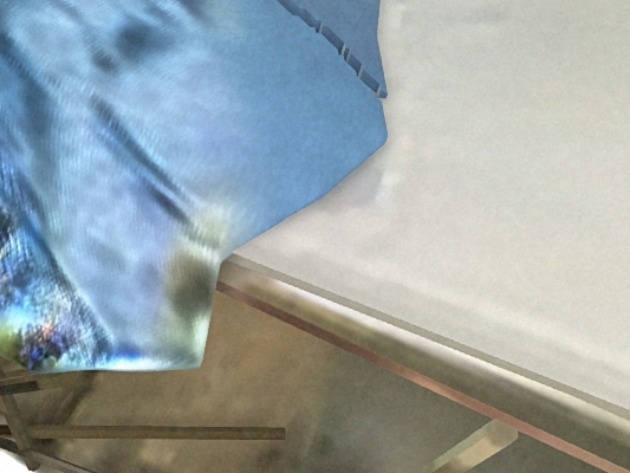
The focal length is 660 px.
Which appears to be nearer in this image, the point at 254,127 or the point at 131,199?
the point at 131,199

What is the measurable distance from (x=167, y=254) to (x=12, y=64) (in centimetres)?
21.2

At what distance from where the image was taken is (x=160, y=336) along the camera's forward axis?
609mm

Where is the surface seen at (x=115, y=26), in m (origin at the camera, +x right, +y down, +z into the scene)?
(-0.185, -0.193, 0.599)

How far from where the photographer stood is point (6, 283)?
59.8 centimetres

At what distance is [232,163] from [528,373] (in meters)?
0.332

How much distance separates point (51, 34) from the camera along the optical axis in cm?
57.5

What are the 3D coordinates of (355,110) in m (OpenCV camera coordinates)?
(0.042, -0.135, 0.704)

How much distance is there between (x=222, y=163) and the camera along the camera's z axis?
60.1cm

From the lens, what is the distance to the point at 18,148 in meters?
0.568

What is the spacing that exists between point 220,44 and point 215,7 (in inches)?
1.71

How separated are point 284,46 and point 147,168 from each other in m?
0.203

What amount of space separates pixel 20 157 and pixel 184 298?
0.189 m

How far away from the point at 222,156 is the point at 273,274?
0.120 meters

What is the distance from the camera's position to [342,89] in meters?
0.707

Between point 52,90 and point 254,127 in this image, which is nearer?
point 52,90

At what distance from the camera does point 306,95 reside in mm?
669

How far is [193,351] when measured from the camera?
61.2 centimetres

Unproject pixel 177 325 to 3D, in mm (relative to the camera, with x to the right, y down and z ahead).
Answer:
(-126, 81, 606)

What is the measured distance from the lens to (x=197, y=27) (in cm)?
62.8
